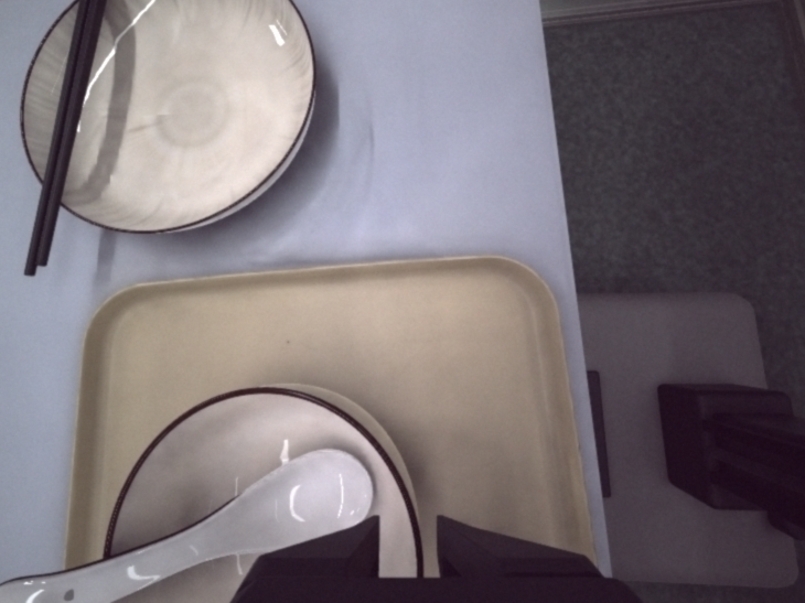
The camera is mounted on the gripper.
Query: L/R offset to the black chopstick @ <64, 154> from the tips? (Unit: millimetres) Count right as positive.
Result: -192
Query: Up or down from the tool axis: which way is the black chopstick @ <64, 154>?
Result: up
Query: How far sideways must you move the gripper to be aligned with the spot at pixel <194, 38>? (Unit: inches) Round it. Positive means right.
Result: -6
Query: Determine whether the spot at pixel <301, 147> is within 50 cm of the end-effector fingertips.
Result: Yes
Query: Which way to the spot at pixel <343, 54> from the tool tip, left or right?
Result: left
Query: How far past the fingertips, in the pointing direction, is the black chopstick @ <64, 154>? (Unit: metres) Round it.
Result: 0.03
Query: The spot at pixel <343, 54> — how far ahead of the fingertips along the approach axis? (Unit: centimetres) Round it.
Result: 6
